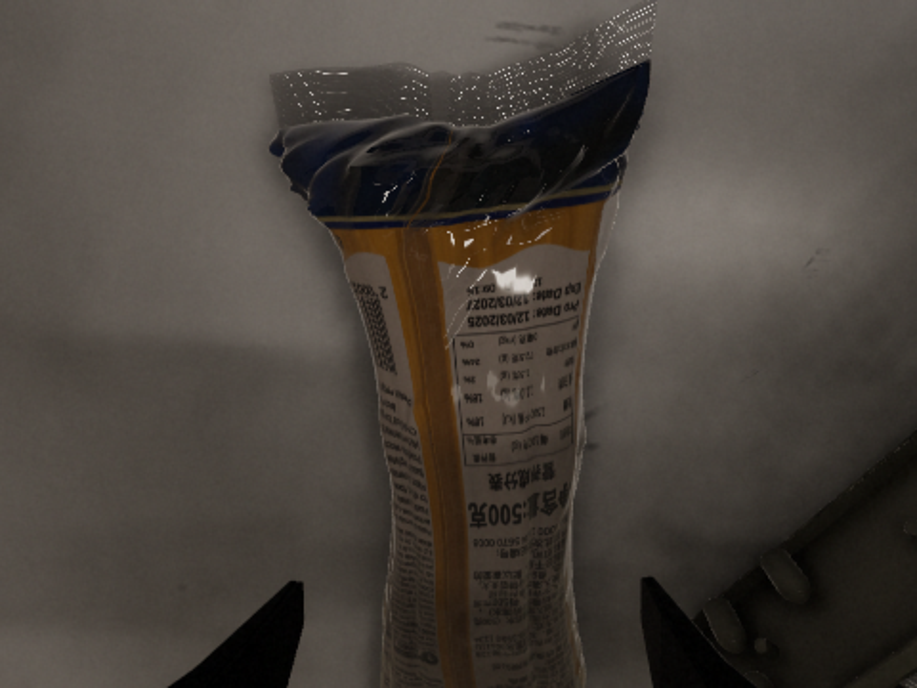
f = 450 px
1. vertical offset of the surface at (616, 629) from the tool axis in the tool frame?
0.050 m down
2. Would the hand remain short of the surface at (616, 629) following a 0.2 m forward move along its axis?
nope
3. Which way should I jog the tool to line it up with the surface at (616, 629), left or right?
right
